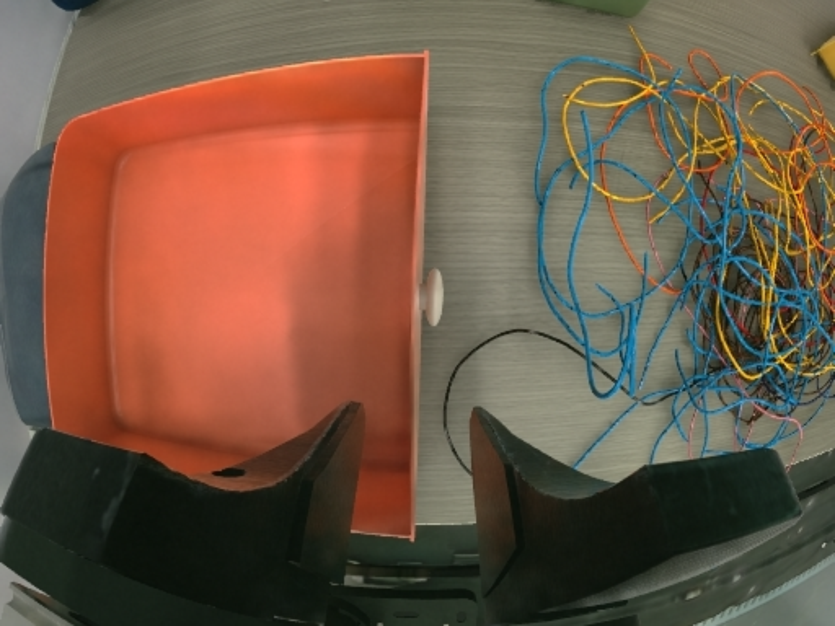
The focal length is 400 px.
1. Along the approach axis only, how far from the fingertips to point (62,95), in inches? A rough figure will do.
7 in forward.
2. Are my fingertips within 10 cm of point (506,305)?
Yes.
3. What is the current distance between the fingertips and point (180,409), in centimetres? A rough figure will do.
The gap is 16 cm.
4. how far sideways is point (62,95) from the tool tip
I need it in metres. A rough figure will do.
0.29 m to the left, approximately.
